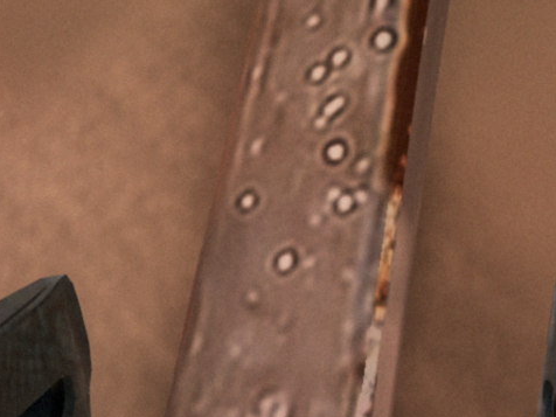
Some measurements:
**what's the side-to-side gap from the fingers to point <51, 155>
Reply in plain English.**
Roughly 6.6 cm left for point <51, 155>.

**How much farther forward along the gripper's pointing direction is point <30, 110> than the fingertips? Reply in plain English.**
Approx. 10.5 cm.

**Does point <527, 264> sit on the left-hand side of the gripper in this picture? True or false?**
false

